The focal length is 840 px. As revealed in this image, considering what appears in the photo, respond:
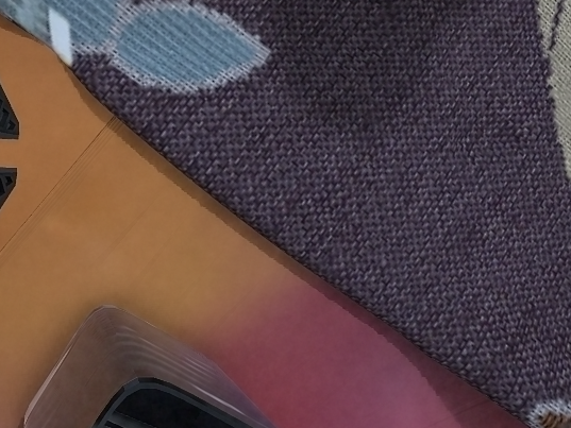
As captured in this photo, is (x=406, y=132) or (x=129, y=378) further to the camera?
(x=406, y=132)

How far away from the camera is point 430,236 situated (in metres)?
0.370

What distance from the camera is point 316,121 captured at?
0.353 m

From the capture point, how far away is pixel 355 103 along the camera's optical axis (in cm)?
36.0

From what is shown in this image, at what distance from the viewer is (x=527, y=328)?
0.380 meters

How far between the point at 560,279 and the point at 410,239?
0.260 ft

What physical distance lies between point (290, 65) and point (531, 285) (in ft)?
0.490

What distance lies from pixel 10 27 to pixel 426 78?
0.585ft

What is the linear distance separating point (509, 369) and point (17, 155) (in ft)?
0.741

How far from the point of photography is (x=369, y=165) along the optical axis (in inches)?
14.23

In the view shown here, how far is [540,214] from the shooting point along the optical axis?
0.391 meters

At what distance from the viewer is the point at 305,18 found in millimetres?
361

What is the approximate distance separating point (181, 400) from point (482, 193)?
0.525 ft

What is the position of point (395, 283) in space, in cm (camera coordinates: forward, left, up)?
(36.6, -4.7, -3.0)

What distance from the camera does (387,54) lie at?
36.7 cm

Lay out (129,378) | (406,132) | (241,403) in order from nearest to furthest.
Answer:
(129,378), (241,403), (406,132)

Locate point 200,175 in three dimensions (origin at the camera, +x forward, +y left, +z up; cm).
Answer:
(33.9, 3.5, 1.6)

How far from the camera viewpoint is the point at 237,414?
0.792 feet

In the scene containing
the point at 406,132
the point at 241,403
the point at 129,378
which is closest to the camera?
the point at 129,378

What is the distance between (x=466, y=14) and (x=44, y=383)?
0.242 m

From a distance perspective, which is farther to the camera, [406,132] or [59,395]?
[406,132]

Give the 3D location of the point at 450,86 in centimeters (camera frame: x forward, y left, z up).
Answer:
(37.6, -7.4, 5.7)
